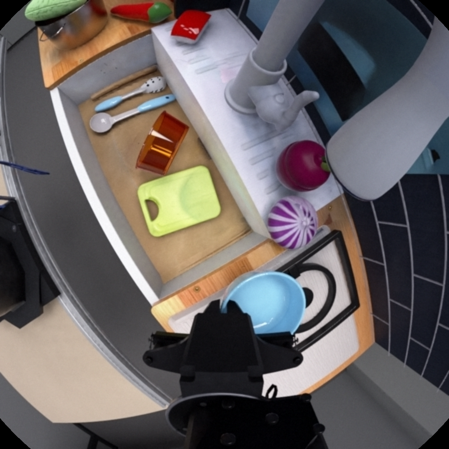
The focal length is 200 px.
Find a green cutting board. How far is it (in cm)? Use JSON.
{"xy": [189, 197], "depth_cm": 28.4}
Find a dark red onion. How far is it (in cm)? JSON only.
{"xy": [304, 157], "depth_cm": 16.7}
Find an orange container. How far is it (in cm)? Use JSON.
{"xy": [159, 151], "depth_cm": 21.0}
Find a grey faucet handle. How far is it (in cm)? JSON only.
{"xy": [277, 105], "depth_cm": 16.0}
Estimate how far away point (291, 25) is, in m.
0.080
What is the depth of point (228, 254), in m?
0.265
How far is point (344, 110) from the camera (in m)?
0.159
